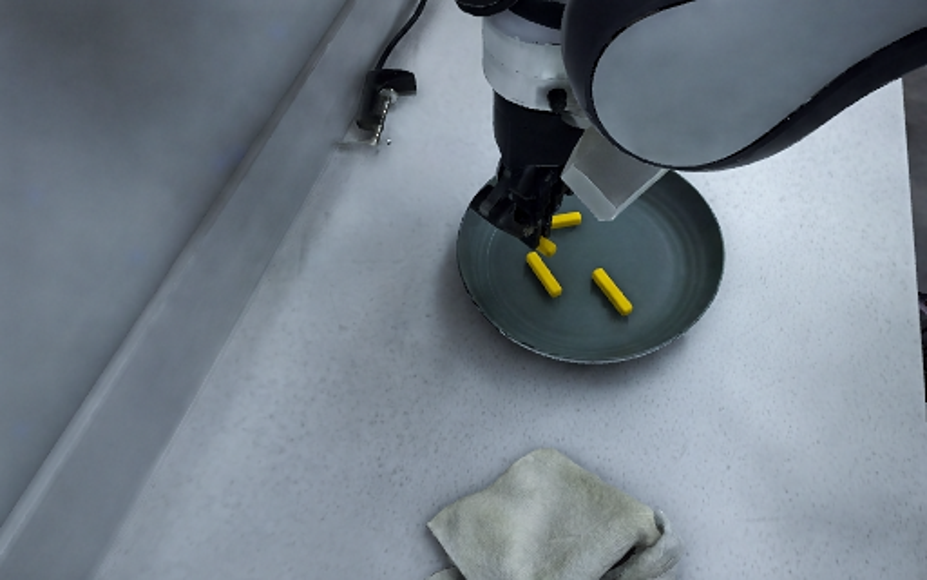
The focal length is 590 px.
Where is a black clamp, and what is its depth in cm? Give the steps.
Location: (391, 82)
Endpoints: (375, 70), (416, 90)
Apparent size = √((416 - 375)² + (90 - 70)²) = 46 px
Physical size ≈ 5.9 cm
Distance from the camera = focal length × physical size / apparent size = 590 × 5.9 / 46 = 75.7 cm
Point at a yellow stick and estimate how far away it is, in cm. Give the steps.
Location: (607, 283)
Endpoints: (595, 270), (628, 313)
Apparent size = √((628 - 595)² + (313 - 270)²) = 54 px
Physical size ≈ 5.3 cm
Distance from the camera = focal length × physical size / apparent size = 590 × 5.3 / 54 = 57.9 cm
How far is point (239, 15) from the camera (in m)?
0.532
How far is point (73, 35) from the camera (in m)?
0.388
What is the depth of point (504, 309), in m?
0.565
